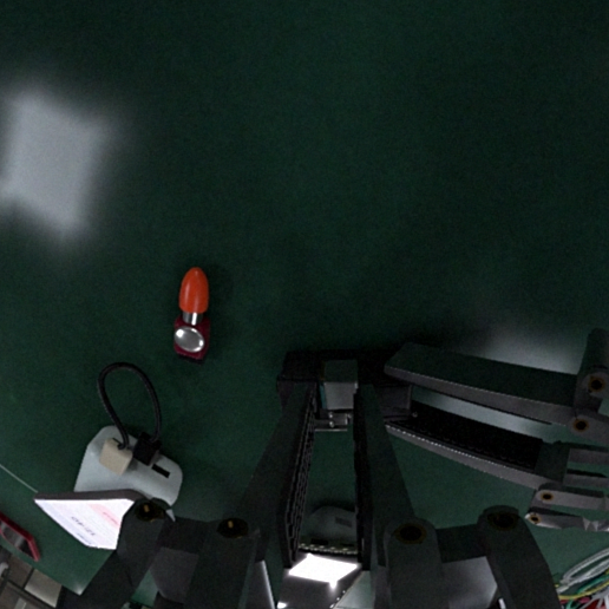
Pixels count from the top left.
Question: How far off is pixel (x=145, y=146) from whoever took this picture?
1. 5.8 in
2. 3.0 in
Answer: 1

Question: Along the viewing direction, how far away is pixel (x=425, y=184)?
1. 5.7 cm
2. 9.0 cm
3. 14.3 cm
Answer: 3

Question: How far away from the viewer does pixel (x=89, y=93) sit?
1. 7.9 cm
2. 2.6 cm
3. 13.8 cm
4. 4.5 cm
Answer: 3

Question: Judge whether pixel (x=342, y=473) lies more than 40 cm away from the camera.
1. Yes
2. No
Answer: 2

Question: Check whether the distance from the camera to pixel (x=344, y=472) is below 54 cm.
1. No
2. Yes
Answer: 2

